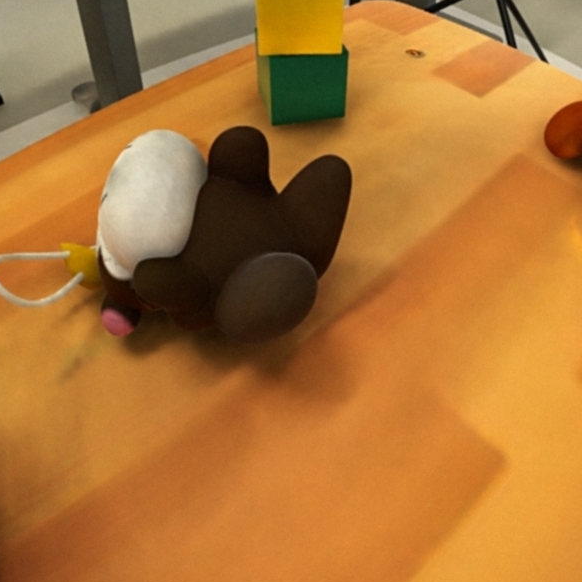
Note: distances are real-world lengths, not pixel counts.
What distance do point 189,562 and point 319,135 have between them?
0.486ft

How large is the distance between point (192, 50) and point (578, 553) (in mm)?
1545

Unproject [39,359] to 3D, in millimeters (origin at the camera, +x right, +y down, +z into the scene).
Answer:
(-66, 20, 127)

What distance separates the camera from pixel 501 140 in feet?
0.616

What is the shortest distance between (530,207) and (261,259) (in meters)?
0.107

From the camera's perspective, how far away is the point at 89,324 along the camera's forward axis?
5.31 inches

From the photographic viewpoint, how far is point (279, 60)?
168 millimetres

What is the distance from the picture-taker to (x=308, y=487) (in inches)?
4.32

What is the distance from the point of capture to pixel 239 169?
0.373 ft

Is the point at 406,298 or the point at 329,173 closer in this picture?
the point at 329,173

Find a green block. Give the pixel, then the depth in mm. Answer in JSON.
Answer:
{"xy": [283, 76], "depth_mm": 174}

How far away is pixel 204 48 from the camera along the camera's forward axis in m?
1.403

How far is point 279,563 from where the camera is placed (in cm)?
9.9

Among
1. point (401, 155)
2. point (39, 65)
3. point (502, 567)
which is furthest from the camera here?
point (39, 65)

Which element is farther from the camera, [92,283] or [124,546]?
[92,283]

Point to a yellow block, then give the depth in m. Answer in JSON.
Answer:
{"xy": [303, 0], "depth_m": 0.152}

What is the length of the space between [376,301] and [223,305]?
48 mm

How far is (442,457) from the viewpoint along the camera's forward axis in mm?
114

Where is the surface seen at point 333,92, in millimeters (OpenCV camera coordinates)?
(17, -73, 184)
